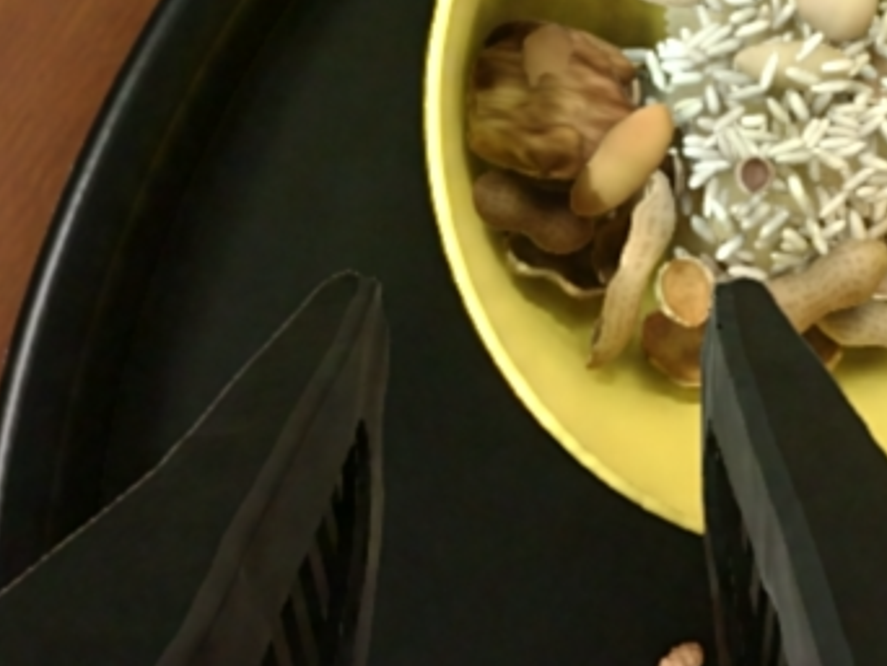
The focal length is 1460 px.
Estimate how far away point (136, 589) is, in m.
0.08
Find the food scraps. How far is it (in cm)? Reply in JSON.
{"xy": [820, 102], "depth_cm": 22.4}
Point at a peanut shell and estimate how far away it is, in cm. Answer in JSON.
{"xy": [657, 195], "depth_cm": 20.8}
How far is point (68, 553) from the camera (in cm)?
8.4
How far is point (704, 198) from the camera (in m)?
0.22
